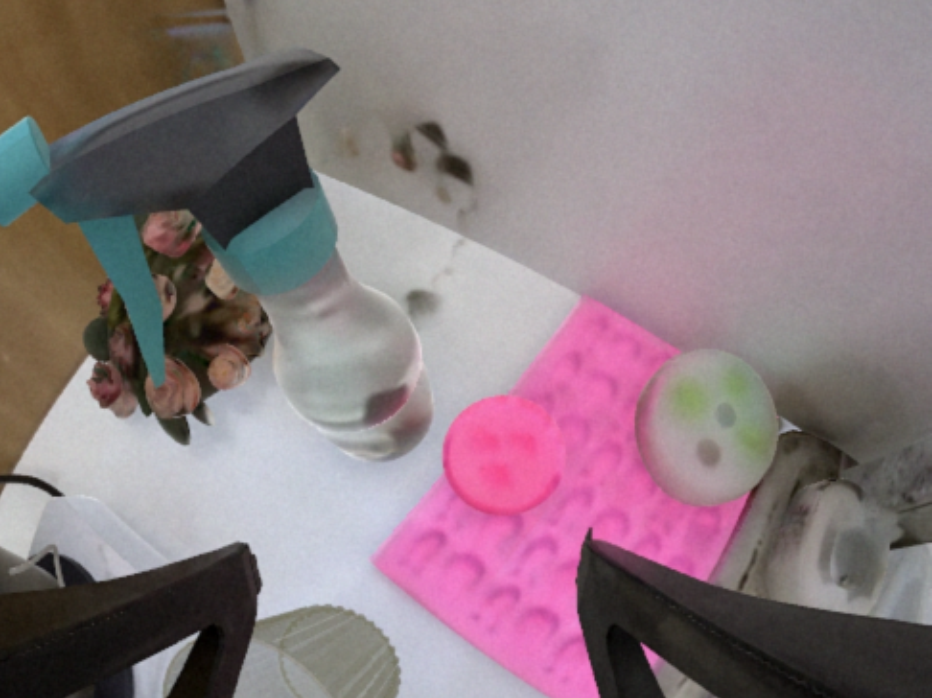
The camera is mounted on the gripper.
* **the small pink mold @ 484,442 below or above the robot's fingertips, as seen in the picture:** Above.
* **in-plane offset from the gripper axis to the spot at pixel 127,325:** 158 mm left, then 37 mm up.
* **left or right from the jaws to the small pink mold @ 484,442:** Right.
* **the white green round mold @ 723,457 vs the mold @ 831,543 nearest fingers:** The white green round mold.
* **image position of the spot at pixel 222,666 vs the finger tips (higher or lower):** Lower.
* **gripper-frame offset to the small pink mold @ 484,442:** 24 mm right, then 16 mm down, then 107 mm forward.
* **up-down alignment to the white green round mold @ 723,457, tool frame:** 17 mm down.
